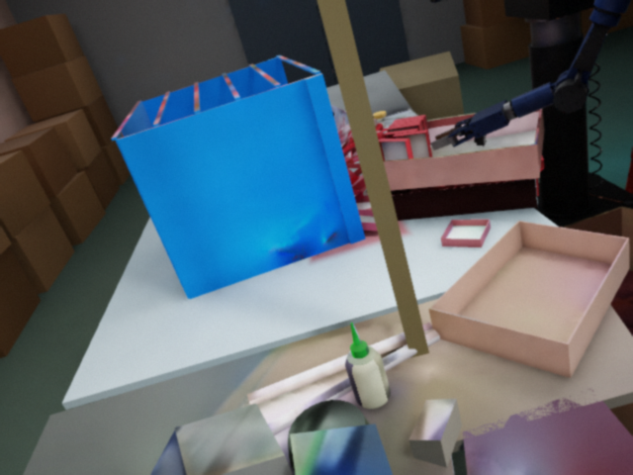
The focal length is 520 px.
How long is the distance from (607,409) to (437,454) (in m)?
0.241

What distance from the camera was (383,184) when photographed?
0.745m

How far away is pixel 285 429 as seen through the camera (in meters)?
0.830

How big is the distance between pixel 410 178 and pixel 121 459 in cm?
85.5

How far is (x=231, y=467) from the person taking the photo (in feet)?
2.168

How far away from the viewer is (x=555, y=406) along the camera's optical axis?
733mm

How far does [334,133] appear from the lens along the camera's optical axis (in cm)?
119.7

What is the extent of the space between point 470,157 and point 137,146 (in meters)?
0.737

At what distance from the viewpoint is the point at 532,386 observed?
77.4 centimetres

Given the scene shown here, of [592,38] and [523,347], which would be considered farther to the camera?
[592,38]

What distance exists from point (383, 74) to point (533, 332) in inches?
96.81

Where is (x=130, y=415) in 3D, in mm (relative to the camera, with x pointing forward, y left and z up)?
(965, 345, -329)

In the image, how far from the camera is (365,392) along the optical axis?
79.9 cm

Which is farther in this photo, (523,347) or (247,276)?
(247,276)

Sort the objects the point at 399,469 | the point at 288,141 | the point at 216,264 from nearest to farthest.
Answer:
the point at 399,469 → the point at 288,141 → the point at 216,264

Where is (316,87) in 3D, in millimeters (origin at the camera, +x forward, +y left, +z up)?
(1148, -1, 330)

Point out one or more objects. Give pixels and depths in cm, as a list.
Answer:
- beige cardboard box (517, 318): 90.6 cm
- box lid (468, 234): 120.5 cm
- blue crate (221, 202): 121.3 cm
- long whitish roll (266, 394): 88.8 cm
- white glue bottle (365, 364): 78.2 cm

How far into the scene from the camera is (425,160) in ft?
4.023
